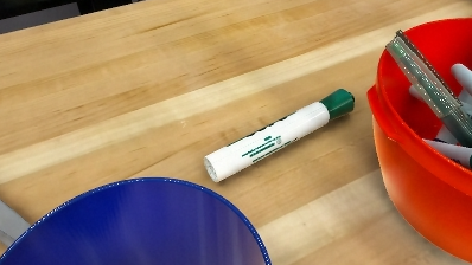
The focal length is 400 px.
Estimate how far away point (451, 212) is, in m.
0.17
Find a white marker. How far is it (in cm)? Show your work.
Location: (246, 149)
Edge pixels: (207, 171), (327, 109)
Size in pixels = √((327 − 207)² + (171 − 109)²) = 135 px
True size ≈ 9.1 cm
Distance = focal length × true size ÷ size in pixels = 400 × 9.1 ÷ 135 = 27.0 cm
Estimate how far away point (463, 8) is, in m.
0.42
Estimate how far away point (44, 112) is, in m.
0.31
